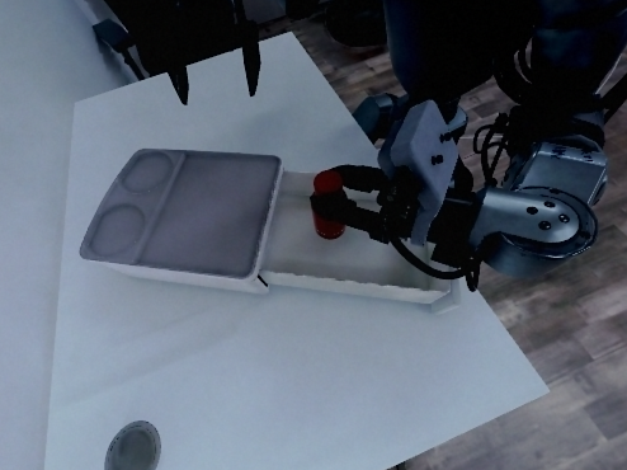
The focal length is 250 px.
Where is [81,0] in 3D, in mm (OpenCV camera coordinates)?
(-916, -918, 963)

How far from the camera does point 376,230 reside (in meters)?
0.201

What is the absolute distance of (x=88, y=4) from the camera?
1.008m

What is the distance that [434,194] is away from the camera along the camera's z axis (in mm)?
167

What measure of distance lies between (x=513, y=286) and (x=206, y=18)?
1.318 meters

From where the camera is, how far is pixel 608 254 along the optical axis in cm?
109.4

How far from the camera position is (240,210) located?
33.4 cm

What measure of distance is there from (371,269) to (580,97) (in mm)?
269

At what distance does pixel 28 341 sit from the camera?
0.330m

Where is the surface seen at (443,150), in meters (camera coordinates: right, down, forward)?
(0.086, -0.056, 0.171)

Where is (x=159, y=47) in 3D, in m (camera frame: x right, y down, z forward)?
(-0.761, -0.912, 1.208)

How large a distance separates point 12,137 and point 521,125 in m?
0.793

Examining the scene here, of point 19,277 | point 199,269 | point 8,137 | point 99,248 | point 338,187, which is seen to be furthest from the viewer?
point 8,137

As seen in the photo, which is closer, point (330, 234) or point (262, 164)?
point (330, 234)

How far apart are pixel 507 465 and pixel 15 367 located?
1.277 m

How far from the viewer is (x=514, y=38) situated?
24.7 cm

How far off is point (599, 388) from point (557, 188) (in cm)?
122.7

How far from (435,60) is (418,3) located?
0.068 m

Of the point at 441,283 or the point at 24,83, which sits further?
the point at 24,83

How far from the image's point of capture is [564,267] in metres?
1.084

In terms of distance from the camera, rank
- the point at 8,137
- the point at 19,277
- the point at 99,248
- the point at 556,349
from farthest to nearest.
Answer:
the point at 556,349 > the point at 8,137 > the point at 19,277 > the point at 99,248

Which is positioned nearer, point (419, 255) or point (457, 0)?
point (457, 0)

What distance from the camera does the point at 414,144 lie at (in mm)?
148
